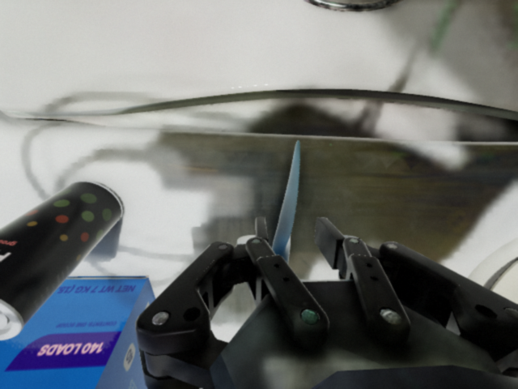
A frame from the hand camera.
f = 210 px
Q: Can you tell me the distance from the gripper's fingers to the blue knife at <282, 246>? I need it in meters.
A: 0.021 m
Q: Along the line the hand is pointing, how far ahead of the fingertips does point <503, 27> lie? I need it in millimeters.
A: 29 mm
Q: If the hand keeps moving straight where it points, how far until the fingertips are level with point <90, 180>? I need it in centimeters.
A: 0.7 cm
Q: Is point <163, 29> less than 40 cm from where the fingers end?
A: yes
